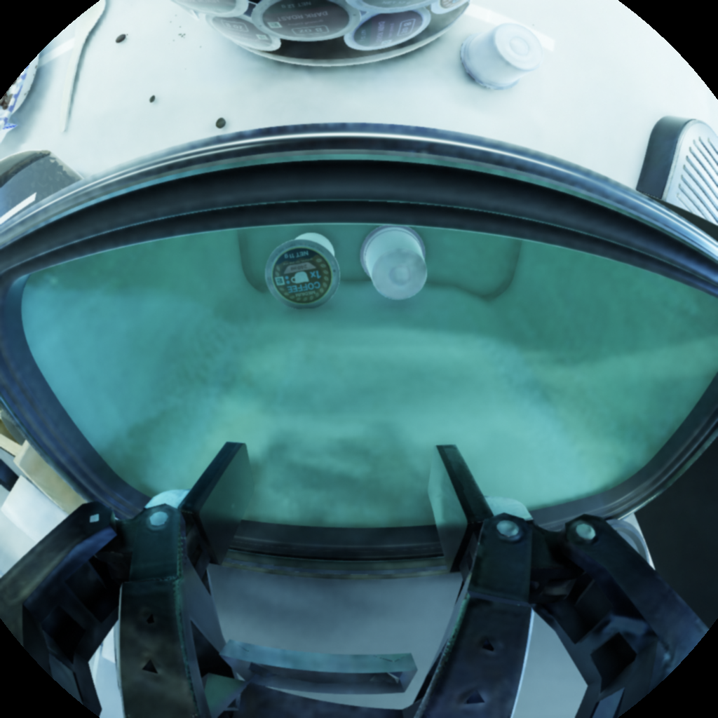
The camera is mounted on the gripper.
Can you tell how far the coffee pod at (313, 282) is from the camera? In cm, please. A rough figure will do. Don't use digits.
Nineteen centimetres
Can you tell how far the point at (281, 607) is from the camera? In cm, please. A rough figure will do. Don't use digits.
Eight centimetres
Can you tell how far the point at (184, 422) is from the camera? In cm, please. A rough figure will do. Don't use digits.
Thirteen centimetres
Can you tell how far the point at (568, 429) is from the camera? In cm, please. A rough figure will do. Don't use digits.
Thirteen centimetres
Can you tell how far the point at (86, 314) is from the camera? In cm, please. A rough figure will do. Don't use digits.
Seven centimetres
Can you tell how far the point at (557, 360) is from the camera? In cm, please. A rough figure will do. Don't use digits.
Seventeen centimetres
please estimate depth for the point at (229, 118)
In cm, please. A rough figure will do. Don't use digits.
Sixteen centimetres
